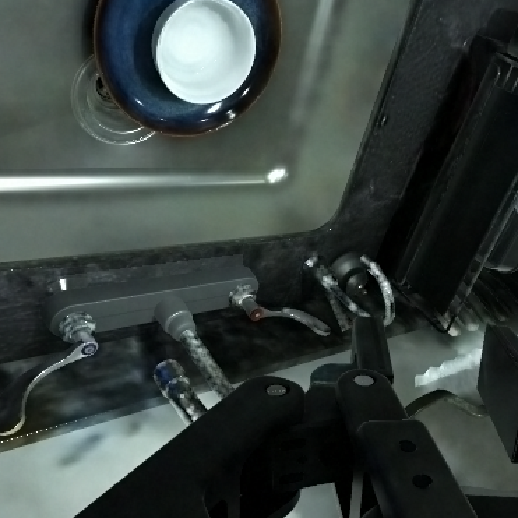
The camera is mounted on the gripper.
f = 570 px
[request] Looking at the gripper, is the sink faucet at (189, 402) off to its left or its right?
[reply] Left.
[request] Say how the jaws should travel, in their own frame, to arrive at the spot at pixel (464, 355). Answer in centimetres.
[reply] Right 10.5 cm, down 18.9 cm, forward 38.4 cm.
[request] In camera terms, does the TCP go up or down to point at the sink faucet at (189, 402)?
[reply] Down.
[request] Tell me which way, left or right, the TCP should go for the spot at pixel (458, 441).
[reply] Right.
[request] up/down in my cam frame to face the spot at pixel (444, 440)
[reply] Down.
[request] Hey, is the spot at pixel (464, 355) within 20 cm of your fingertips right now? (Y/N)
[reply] N.
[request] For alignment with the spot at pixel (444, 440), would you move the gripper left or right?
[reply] Right.
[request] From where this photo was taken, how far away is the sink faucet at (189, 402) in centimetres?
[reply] About 42.1 cm.
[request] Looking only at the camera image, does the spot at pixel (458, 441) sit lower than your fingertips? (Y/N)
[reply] Y.
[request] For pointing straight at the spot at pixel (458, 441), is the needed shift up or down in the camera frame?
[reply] Down.
